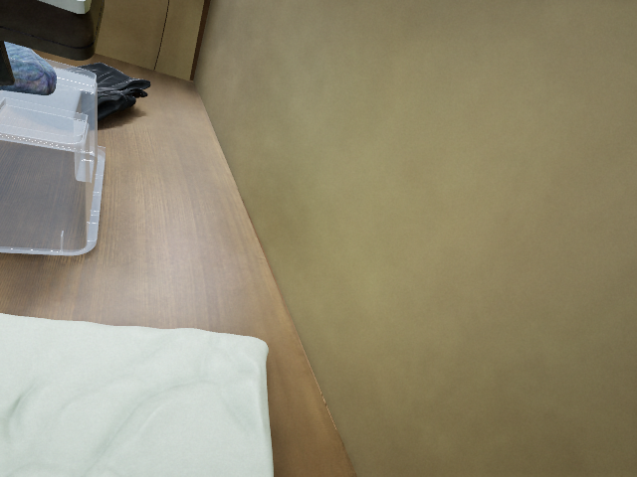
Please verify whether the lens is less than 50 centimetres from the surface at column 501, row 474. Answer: yes
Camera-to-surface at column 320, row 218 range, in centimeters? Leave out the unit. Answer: 42.3
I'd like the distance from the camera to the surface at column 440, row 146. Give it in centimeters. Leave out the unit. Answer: 28.0
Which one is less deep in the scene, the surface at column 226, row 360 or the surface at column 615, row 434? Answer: surface at column 615, row 434
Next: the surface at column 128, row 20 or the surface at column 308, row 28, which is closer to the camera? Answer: surface at column 308, row 28
